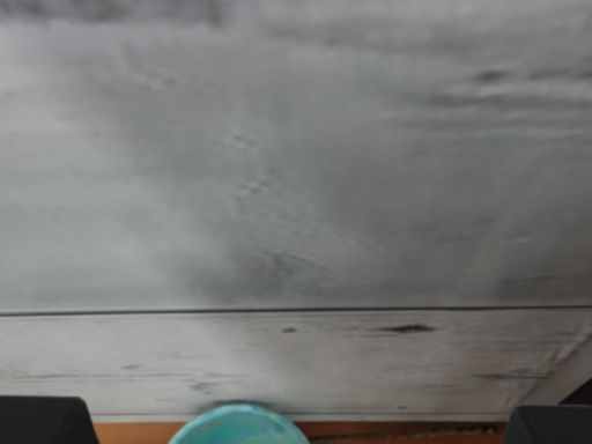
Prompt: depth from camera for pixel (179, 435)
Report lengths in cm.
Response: 19.9 cm

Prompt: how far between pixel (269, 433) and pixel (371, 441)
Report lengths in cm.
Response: 4.4 cm

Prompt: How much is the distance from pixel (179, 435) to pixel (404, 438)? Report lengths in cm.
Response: 9.0 cm

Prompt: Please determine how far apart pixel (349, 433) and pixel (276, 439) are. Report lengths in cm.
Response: 3.2 cm

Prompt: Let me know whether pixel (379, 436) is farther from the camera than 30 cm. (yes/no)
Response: No

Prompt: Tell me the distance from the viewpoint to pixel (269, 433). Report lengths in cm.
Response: 21.6 cm

